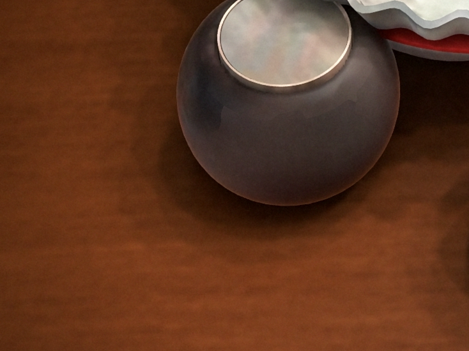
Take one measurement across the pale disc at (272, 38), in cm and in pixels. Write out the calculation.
True size ≈ 4.1 cm
Edges: (217, 38), (351, 38)
Size in pixels = 351 - 217 = 134 px
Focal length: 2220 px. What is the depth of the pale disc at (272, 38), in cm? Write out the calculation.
Depth = focal length × true size / size in pixels = 2220 × 4.1 / 134 = 67.9 cm
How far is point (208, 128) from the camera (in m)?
0.674
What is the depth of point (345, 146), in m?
0.672
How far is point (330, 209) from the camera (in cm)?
70.4
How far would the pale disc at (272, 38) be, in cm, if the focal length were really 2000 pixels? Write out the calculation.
Depth = focal length × true size / size in pixels = 2000 × 4.1 / 134 = 61.2 cm
